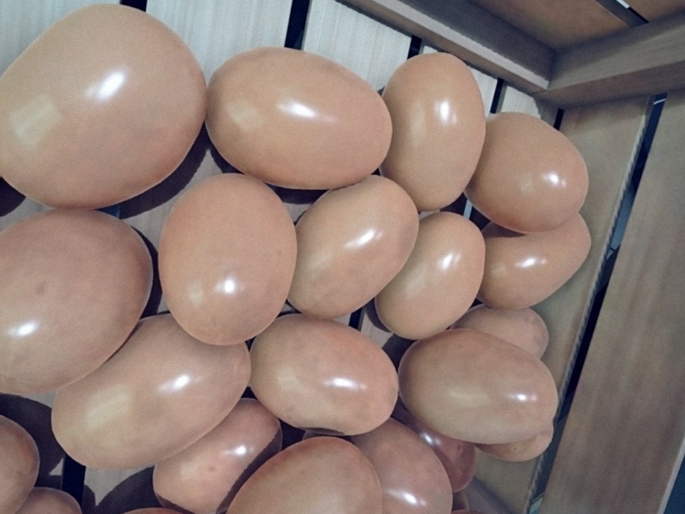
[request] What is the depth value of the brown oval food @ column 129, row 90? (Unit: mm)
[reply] 117
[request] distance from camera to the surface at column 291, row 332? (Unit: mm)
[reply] 183
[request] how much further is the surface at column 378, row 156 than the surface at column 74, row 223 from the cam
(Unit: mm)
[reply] 36
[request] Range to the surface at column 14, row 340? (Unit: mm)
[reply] 103
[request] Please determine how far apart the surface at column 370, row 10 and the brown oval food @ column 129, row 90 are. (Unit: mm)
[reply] 145
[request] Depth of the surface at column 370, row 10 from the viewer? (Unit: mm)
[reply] 203
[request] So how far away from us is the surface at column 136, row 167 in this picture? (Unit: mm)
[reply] 130
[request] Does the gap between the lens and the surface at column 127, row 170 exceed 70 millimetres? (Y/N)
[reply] Y
